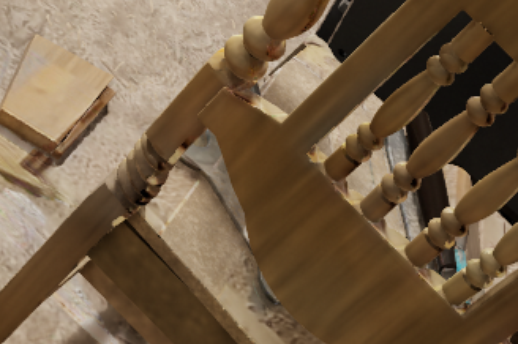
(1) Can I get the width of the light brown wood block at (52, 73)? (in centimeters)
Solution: 10 cm.
